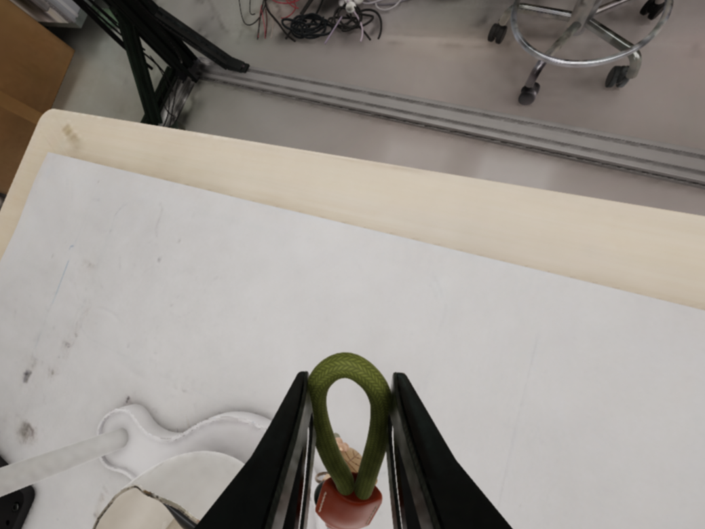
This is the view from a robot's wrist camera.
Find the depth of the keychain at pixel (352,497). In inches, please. 4.7 in, roughly.
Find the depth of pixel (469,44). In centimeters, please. 99.8 cm from the camera.
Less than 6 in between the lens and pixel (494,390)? Nope
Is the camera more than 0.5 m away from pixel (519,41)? Yep
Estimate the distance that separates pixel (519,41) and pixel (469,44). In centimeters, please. About 22.7 cm apart.
